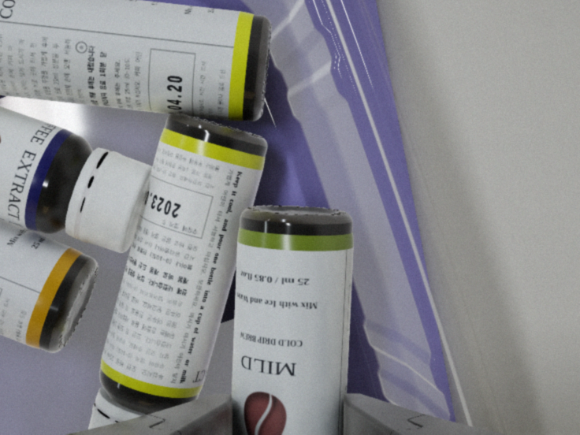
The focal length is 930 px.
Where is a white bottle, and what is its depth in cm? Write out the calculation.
Pixel: (279, 381)
Edge pixels: (234, 319), (349, 323)
Size in pixels = √((349 - 234)² + (323 - 319)²) = 115 px
Real size ≈ 2.3 cm
Distance = focal length · real size / size in pixels = 930 · 2.3 / 115 = 18.6 cm
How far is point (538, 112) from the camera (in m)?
0.219
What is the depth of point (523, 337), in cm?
22.4
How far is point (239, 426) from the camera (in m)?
0.187
